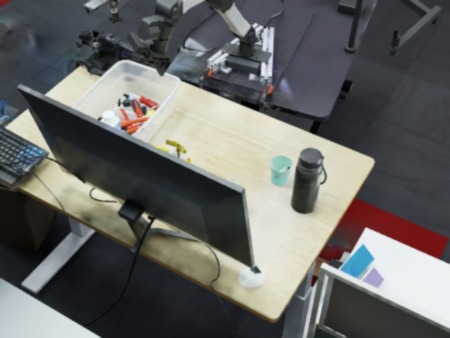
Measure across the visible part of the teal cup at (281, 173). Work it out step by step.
True size ≈ 10.0 cm
Opposite edges: (281, 155), (281, 185)
Apparent size = 185 - 155 = 30 px
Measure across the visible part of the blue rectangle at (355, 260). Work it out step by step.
True size ≈ 6.3 cm
Opposite edges: (350, 256), (364, 269)
Apparent size = √((364 - 350)² + (269 - 256)²) = 19 px
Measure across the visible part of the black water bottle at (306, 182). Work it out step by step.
True size ≈ 8.1 cm
Opposite edges: (294, 181), (319, 185)
Apparent size = √((319 - 294)² + (185 - 181)²) = 25 px
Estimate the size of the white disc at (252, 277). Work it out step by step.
True size ≈ 7.8 cm
Opposite edges: (239, 284), (262, 273)
Apparent size = √((262 - 239)² + (284 - 273)²) = 25 px
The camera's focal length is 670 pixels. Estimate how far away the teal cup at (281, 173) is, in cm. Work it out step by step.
Depth = focal length × true size / apparent size = 670 × 10.0 / 30 = 223.3 cm
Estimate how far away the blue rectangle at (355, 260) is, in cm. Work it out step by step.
Depth = focal length × true size / apparent size = 670 × 6.3 / 19 = 222.2 cm
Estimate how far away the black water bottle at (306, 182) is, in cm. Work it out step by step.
Depth = focal length × true size / apparent size = 670 × 8.1 / 25 = 217.1 cm
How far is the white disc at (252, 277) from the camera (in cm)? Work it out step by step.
Depth = focal length × true size / apparent size = 670 × 7.8 / 25 = 209.0 cm
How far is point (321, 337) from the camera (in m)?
2.04
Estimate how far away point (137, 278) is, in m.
2.92
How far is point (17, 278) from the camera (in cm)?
291.1
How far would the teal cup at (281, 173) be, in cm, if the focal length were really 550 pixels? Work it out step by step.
Depth = focal length × true size / apparent size = 550 × 10.0 / 30 = 183.3 cm
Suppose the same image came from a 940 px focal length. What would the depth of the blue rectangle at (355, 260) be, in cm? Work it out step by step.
Depth = focal length × true size / apparent size = 940 × 6.3 / 19 = 311.7 cm
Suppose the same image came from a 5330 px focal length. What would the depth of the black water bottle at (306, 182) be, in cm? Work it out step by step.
Depth = focal length × true size / apparent size = 5330 × 8.1 / 25 = 1726.9 cm
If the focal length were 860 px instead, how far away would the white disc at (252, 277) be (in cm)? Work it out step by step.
Depth = focal length × true size / apparent size = 860 × 7.8 / 25 = 268.3 cm
